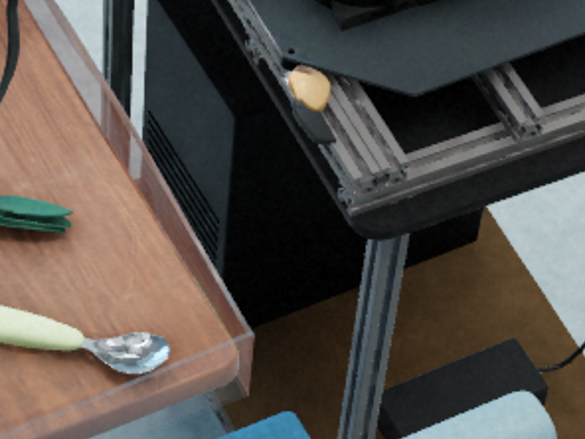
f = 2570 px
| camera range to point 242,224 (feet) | 7 |
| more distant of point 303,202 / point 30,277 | point 303,202 |
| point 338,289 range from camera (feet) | 7 |
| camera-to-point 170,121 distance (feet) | 7 |
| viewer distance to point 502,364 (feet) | 7 |
